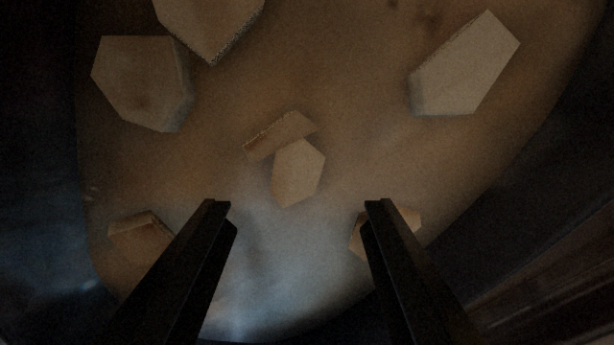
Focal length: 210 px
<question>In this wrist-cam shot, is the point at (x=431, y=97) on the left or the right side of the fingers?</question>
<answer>right</answer>
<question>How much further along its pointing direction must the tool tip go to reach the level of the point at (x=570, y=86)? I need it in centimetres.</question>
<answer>around 3.5 cm</answer>
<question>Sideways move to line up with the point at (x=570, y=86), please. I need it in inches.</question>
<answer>right 5.6 in</answer>
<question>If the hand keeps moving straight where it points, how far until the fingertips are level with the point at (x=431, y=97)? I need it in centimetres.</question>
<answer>around 1.1 cm</answer>
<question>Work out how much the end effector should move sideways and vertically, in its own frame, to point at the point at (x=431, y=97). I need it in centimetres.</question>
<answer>right 5.8 cm; up 5.3 cm</answer>
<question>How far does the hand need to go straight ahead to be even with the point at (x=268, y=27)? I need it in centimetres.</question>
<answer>around 1.7 cm</answer>
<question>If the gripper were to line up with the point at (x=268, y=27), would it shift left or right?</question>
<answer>left</answer>
